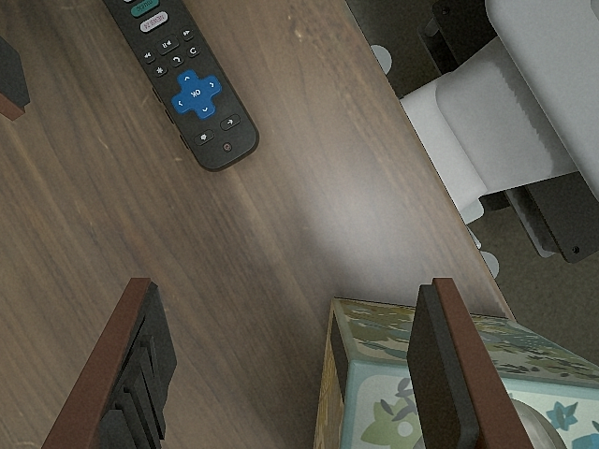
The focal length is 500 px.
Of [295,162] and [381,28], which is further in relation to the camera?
[381,28]

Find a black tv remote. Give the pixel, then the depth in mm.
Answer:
[156,41], 287 mm

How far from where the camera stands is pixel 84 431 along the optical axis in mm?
81

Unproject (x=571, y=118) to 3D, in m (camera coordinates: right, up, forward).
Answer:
(0.286, 0.112, 0.525)

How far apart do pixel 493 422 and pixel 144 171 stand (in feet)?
0.88

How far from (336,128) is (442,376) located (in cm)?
23.1

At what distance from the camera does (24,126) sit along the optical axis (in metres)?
0.31

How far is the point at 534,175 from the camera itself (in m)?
0.67

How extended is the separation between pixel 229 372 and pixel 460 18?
692 mm

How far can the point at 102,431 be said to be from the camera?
8.3cm

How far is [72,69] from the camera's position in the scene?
305mm

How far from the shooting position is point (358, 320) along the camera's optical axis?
0.25 metres

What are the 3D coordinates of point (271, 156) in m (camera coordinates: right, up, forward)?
(-0.017, 0.042, 0.307)

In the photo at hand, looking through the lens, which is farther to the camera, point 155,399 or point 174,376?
point 174,376

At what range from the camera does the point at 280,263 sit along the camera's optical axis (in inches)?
12.19

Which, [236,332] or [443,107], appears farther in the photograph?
[443,107]

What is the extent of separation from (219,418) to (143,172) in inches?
6.30

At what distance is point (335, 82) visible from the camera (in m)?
0.31
